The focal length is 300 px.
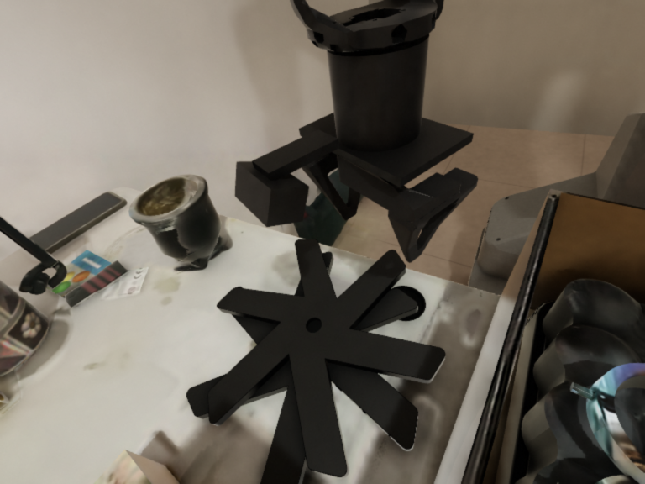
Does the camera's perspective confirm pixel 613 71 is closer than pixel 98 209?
No

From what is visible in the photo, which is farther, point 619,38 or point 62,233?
point 619,38

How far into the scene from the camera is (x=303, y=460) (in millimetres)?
241

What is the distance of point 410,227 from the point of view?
182mm

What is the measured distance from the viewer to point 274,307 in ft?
1.088

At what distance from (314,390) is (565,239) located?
0.246m

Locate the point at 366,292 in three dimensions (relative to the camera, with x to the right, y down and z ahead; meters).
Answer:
(0.047, 0.054, 0.317)

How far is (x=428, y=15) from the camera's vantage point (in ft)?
0.474

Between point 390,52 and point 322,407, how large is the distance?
0.259 m

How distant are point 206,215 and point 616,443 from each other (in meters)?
0.396

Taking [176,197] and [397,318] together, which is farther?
[176,197]

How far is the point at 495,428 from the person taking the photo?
131mm

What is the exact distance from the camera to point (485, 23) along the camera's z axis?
5.185ft

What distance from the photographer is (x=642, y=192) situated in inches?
17.84

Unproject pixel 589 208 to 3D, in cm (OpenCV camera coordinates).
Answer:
(19.8, -2.5, 22.3)

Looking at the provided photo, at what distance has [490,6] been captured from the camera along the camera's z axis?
1526mm

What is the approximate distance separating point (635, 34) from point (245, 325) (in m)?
2.071

